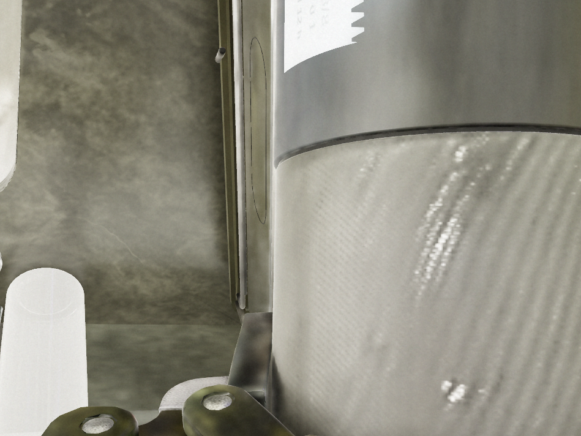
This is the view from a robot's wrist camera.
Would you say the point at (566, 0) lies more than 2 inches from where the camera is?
Yes.
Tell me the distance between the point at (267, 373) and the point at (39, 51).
It's about 15.4 inches.
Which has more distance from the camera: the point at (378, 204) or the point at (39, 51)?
That's the point at (39, 51).
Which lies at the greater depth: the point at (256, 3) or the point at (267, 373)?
The point at (256, 3), it's more distant.
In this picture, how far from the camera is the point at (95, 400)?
About 20.6 inches from the camera.
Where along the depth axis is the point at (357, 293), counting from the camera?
Around 4.3 inches.
